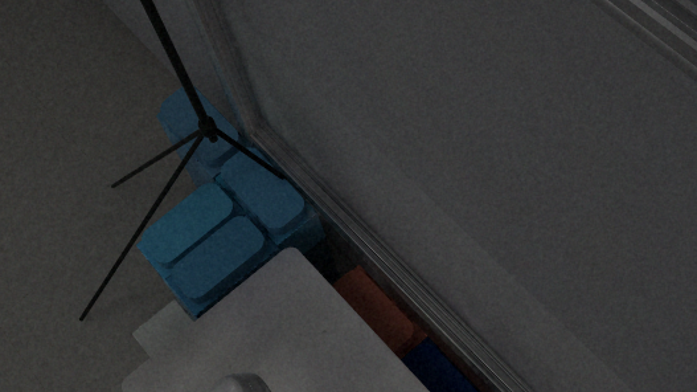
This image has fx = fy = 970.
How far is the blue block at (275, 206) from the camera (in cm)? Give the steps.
True size ≈ 34.4 cm
Edge pixels: (230, 157), (312, 246)
Apparent size = sqrt((312 - 230)^2 + (246 - 157)^2) = 121 px
Depth = focal length * true size / apparent size = 970 * 34.4 / 121 = 275.8 cm
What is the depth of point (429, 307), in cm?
250.5
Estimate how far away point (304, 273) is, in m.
2.561
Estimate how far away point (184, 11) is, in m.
2.684
